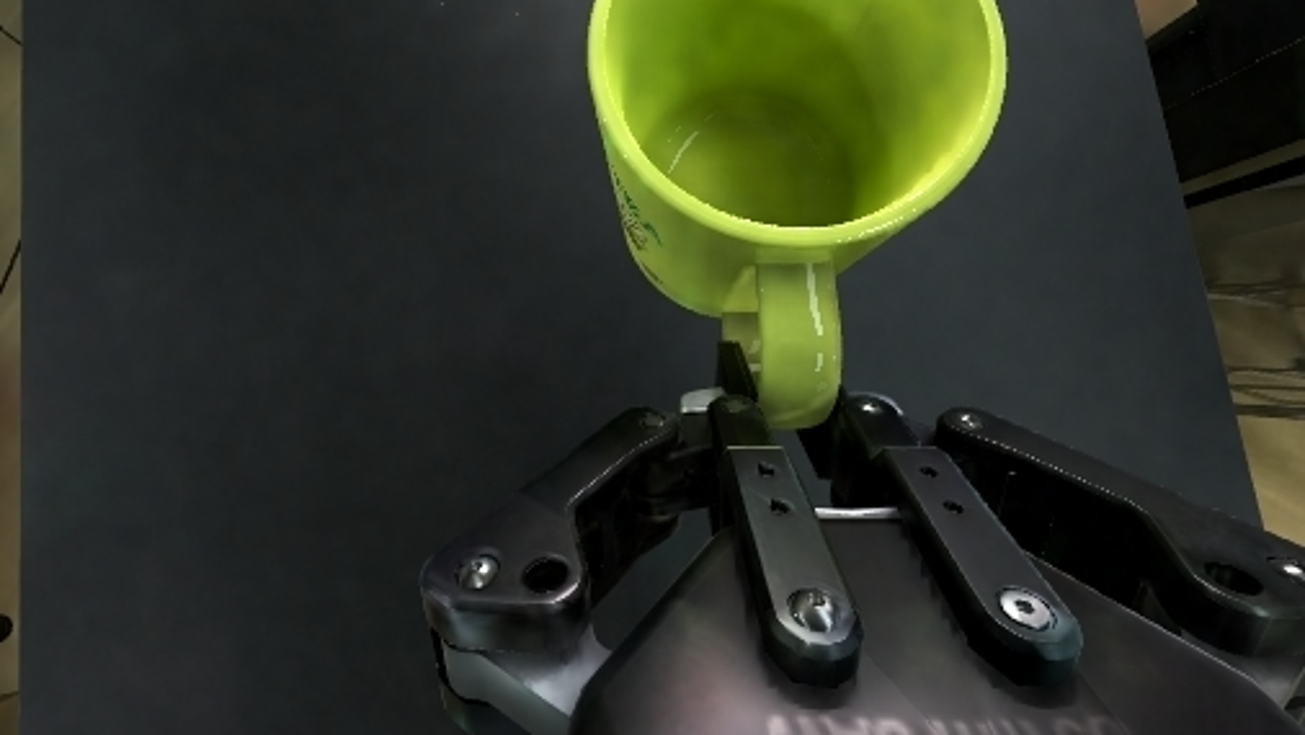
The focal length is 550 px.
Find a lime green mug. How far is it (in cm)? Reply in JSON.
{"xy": [749, 143], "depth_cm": 20.0}
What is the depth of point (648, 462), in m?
0.109
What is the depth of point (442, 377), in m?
0.320
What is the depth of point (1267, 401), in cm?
103.6
